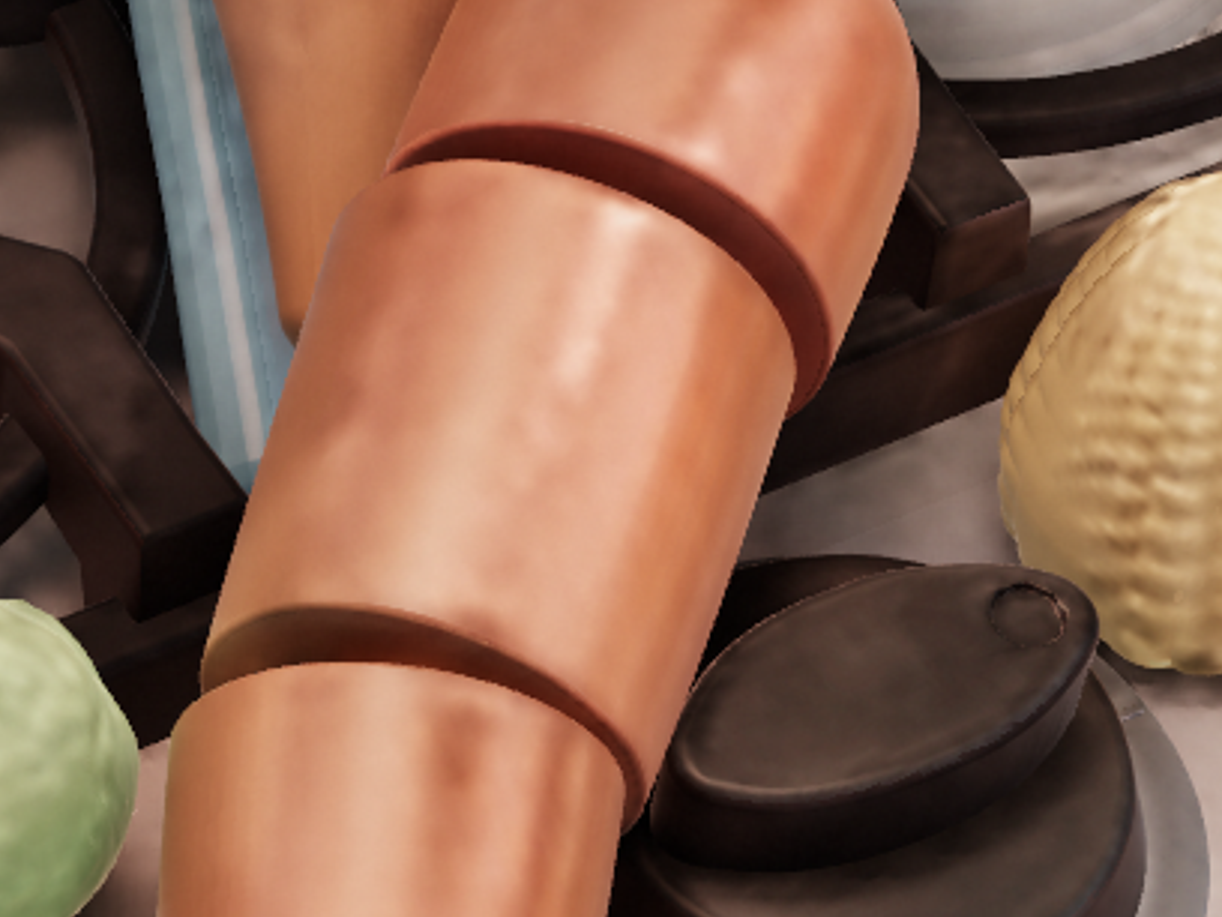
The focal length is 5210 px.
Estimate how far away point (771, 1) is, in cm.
39.7
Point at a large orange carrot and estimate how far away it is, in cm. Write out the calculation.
Position in the image: (750, 148)
Edge pixels: (206, 645), (648, 796)
Span in pixels = sqrt((648 - 206)**2 + (796 - 645)**2) = 467 px
True span ~ 3.4 cm
Depth = focal length * true span / span in pixels = 5210 * 3.4 / 467 = 37.9 cm
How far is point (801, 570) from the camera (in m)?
0.416
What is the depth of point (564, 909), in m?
0.370
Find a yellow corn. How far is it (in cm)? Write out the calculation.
Position in the image: (1172, 439)
Edge pixels: (1214, 174), (1214, 673)
Span in pixels = 673 - 174 = 499 px
True span ~ 4.1 cm
Depth = focal length * true span / span in pixels = 5210 * 4.1 / 499 = 42.8 cm
